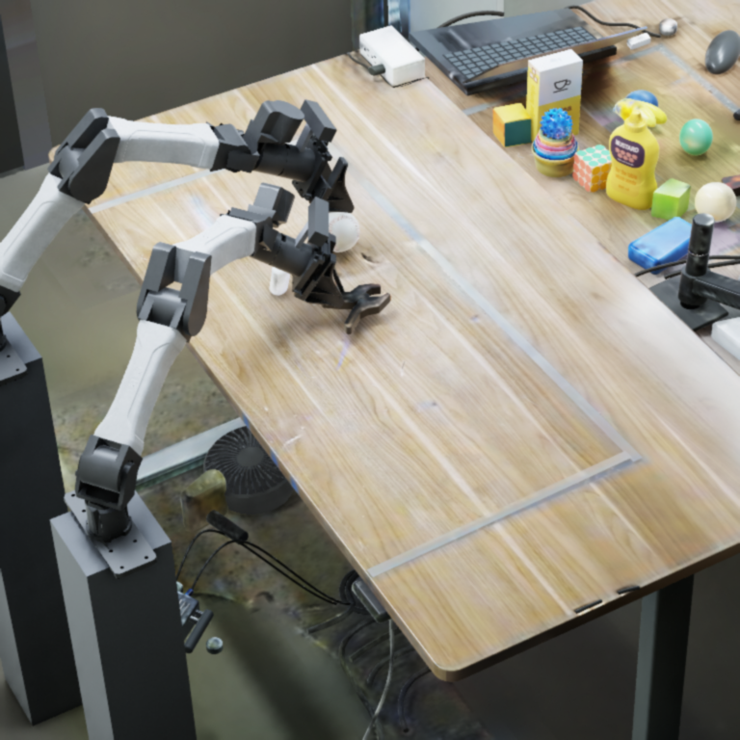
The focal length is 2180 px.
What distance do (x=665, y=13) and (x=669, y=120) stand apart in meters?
0.383

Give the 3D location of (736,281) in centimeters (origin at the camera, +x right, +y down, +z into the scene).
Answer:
(61.4, -14.8, 365.0)

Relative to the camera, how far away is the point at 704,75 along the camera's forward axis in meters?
4.297

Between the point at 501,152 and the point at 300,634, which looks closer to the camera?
the point at 501,152

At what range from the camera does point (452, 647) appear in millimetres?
3120

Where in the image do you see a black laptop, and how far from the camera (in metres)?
[471, 44], 4.372 metres

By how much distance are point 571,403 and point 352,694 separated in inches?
37.88

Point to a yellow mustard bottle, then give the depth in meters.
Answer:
(628,147), 3.900 meters

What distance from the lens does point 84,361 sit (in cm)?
495.3

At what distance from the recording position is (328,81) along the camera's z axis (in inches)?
166.25

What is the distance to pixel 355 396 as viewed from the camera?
139.05 inches

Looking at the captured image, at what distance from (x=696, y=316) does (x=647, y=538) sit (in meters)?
0.574

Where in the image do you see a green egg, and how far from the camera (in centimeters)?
(695,138), 404.9 centimeters

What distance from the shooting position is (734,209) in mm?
3916

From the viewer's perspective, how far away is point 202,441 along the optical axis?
15.386ft

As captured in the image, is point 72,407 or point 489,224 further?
point 72,407

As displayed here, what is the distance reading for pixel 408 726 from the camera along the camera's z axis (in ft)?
13.543

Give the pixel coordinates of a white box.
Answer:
[406,66]

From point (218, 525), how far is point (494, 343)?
0.747 metres

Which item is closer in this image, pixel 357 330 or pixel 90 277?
pixel 357 330

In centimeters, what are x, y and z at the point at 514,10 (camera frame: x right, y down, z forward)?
(35.9, -89.6, 542.4)
